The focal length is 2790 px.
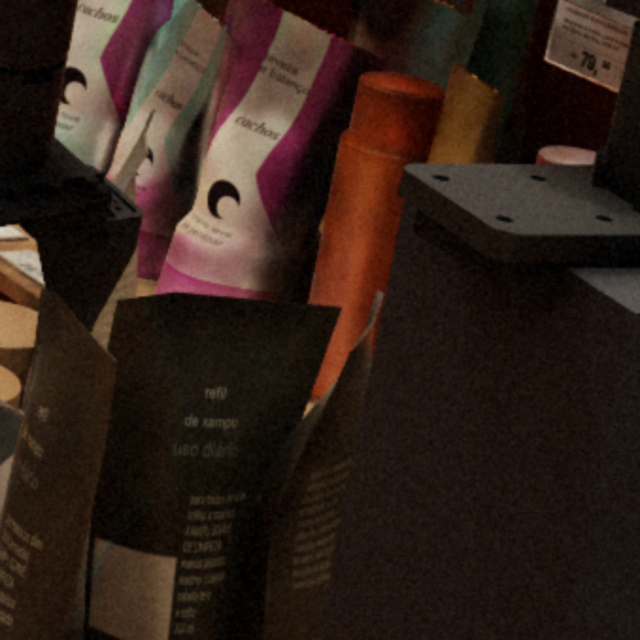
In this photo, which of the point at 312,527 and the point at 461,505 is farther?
the point at 312,527

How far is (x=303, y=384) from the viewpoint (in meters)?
1.26

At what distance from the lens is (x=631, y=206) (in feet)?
3.11

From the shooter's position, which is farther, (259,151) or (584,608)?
(259,151)

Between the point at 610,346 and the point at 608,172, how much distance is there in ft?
0.29

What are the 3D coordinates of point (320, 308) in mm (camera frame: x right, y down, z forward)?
(0, -5, 1243)

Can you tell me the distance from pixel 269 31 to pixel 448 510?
0.67m

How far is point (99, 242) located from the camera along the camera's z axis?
131.3 cm

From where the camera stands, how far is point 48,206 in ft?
4.19

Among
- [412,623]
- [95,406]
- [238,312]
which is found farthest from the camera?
[238,312]

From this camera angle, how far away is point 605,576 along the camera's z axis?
92.1cm

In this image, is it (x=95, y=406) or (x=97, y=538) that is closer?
(x=95, y=406)

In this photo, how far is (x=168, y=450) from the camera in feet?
4.07

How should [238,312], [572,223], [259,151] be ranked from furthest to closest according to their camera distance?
[259,151], [238,312], [572,223]

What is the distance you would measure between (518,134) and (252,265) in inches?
15.42

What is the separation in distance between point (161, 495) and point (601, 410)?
383 millimetres

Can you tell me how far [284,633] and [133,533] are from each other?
89mm

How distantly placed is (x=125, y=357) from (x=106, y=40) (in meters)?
0.54

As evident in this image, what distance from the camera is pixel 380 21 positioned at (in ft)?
6.15

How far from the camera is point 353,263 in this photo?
1524mm

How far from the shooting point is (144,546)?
125.1 centimetres

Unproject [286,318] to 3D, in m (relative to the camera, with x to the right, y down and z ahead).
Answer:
(-0.015, -0.001, 1.243)

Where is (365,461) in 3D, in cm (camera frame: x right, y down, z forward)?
(1.7, 5.2, 102.5)
